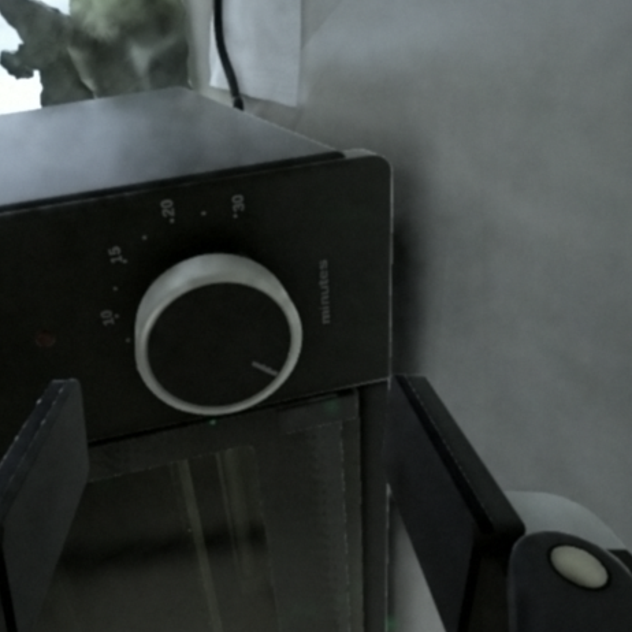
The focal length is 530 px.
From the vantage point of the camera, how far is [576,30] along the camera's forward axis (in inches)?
3.86

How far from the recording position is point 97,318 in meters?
0.133

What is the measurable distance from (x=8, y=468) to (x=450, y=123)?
4.77 inches

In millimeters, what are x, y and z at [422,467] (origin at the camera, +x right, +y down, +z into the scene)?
(15, 22, 88)

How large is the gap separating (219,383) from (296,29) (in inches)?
5.77

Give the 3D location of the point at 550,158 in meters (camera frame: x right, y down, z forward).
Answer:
(0.044, -0.032, 0.112)

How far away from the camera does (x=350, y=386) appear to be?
0.566ft

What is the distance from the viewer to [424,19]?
132mm

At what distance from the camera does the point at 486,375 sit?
0.152m

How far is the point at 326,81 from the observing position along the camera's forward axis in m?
0.188

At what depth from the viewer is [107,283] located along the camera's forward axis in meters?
0.130

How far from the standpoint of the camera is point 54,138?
0.610 feet

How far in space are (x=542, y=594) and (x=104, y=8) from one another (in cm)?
39.6

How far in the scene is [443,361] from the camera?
6.66 inches

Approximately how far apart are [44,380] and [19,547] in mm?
79

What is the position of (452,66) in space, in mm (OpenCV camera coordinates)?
(30, -61, 128)
